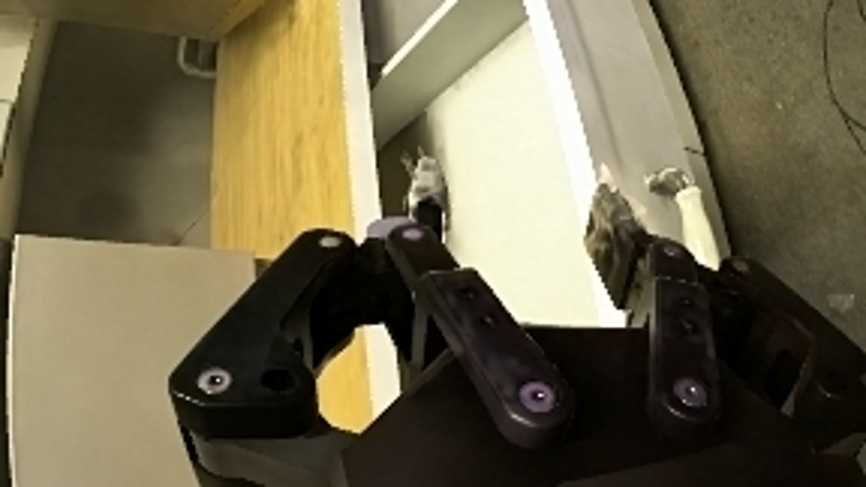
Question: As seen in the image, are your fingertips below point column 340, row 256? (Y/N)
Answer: N

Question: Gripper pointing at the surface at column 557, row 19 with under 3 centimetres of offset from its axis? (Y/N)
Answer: N

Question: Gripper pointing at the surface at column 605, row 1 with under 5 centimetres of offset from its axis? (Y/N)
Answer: N

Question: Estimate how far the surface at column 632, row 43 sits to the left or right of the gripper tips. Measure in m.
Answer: right: 0.131 metres

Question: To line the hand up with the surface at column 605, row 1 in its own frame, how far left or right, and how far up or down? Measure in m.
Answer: right: 0.111 metres, up: 0.051 metres

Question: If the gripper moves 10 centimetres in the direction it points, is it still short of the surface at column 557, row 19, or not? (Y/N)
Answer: Y

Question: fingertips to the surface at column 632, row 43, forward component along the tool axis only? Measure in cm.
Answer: 24.1 centimetres

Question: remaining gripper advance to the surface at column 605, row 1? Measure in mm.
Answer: 257 millimetres

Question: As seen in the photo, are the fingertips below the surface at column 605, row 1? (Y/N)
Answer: Y

